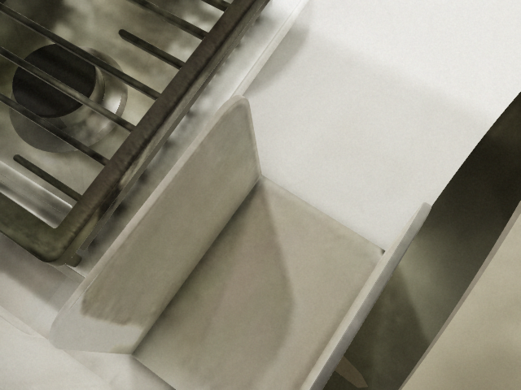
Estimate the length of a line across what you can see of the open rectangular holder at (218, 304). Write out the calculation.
Physical span ≈ 12.8 cm
Edge pixels: (136, 214), (352, 340)
Span in the image = √((352 - 136)² + (340 - 214)²) = 250 px
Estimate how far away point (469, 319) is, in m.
0.135
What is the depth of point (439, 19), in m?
0.480
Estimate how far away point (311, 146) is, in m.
0.443
